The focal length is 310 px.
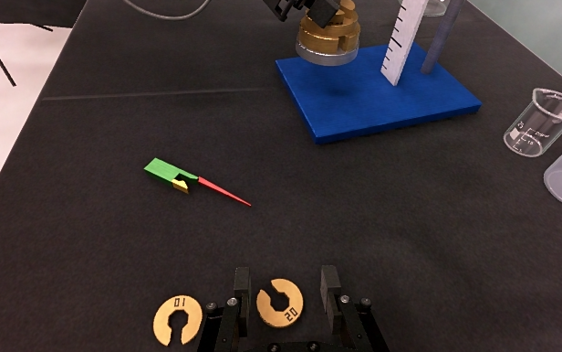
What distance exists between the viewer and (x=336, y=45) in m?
0.254

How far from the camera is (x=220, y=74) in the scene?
352mm

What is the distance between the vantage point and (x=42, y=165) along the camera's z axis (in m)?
0.261

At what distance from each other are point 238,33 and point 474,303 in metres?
0.388

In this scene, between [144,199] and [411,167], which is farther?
[411,167]

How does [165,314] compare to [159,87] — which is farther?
[159,87]

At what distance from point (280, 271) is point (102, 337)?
112 millimetres

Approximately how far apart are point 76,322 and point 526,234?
0.316 meters

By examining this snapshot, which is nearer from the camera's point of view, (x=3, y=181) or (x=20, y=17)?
(x=3, y=181)

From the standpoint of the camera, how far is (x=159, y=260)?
0.697 ft

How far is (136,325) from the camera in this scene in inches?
7.33

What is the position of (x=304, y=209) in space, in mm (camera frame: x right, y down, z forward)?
(18, 26, 242)

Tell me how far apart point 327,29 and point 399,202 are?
5.89 inches

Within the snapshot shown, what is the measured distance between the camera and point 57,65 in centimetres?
35.3

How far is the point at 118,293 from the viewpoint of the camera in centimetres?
19.8

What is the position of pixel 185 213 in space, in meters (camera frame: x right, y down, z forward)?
(-0.073, 0.029, 0.236)

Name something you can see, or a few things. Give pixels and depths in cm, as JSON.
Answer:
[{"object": "small glass beaker", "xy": [521, 139], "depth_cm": 27.7}, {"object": "retort stand", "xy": [360, 107], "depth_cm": 30.1}, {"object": "grey disc", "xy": [307, 51], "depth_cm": 26.5}, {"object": "slotted mass", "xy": [285, 317], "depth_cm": 18.7}]

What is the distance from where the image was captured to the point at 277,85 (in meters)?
0.342
